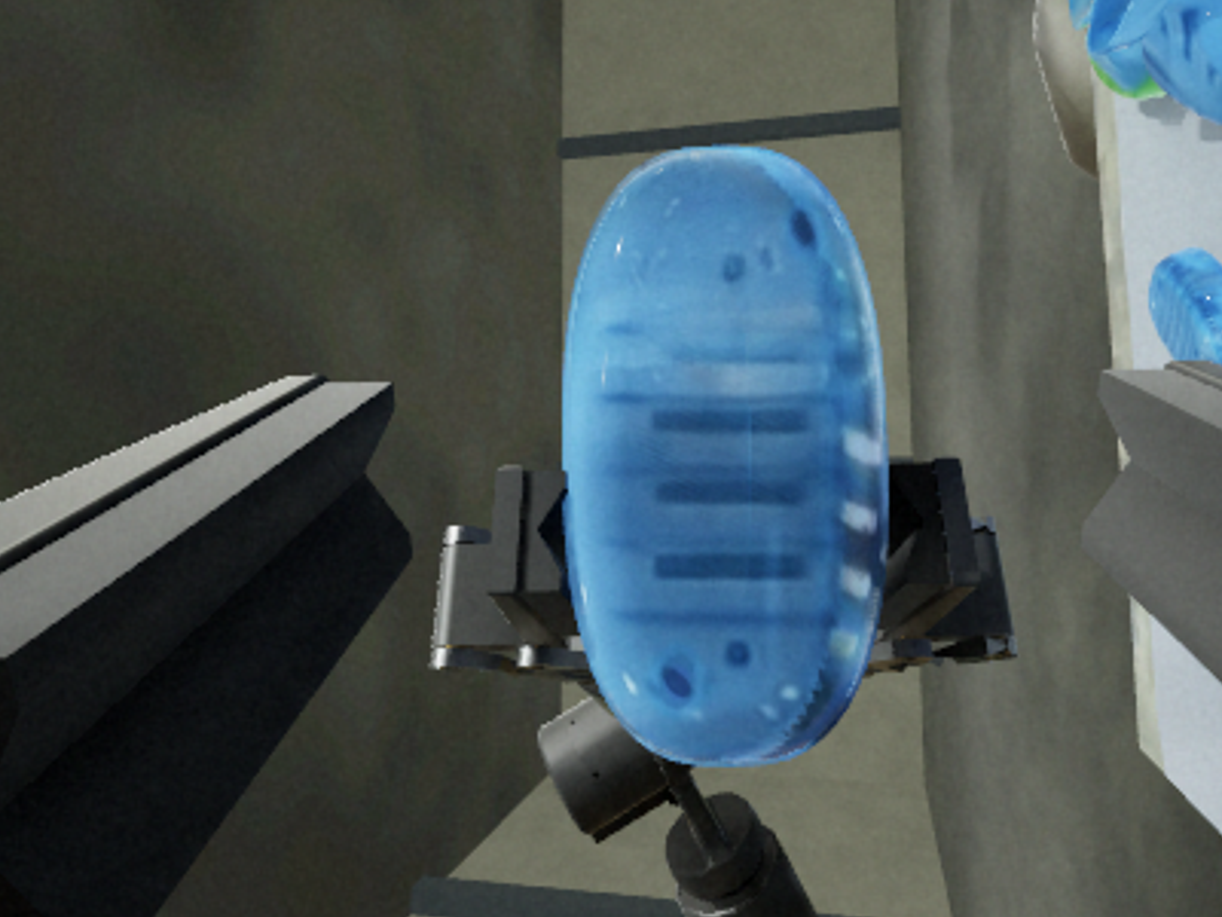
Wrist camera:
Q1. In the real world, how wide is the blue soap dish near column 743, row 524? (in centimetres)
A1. It measures about 5.7 centimetres.

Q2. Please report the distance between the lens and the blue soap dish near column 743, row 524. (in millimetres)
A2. That's 133 millimetres.

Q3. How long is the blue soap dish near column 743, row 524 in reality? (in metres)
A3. It measures roughly 0.103 metres.

